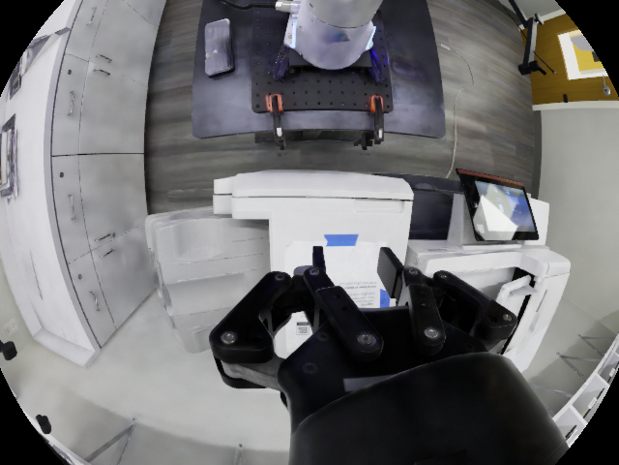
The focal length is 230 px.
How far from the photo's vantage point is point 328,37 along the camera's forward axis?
0.284 m

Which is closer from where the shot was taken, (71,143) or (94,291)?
(71,143)

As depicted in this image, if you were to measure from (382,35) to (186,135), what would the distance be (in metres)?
1.273

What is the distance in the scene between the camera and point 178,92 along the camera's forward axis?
113.9 cm

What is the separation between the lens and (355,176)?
1.473 feet

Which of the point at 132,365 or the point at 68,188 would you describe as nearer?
the point at 68,188

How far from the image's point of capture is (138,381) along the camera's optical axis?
2.089 ft

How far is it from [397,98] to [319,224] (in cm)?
34.6

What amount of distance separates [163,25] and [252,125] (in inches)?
64.25

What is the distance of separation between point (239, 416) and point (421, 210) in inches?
35.04

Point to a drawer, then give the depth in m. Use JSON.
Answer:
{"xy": [67, 131], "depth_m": 0.515}

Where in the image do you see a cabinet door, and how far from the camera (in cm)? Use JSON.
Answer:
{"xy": [120, 182], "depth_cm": 95.9}

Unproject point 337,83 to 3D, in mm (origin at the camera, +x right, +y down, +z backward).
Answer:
(58, -314, -421)

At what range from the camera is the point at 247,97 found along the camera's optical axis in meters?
0.429

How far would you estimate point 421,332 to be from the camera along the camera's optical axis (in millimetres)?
72

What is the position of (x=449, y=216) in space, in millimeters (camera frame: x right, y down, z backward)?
(418, -48, -609)

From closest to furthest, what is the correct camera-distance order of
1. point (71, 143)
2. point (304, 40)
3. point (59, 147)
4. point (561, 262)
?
point (304, 40)
point (561, 262)
point (59, 147)
point (71, 143)

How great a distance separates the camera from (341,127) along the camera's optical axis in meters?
0.461

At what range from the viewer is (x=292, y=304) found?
12.2 centimetres
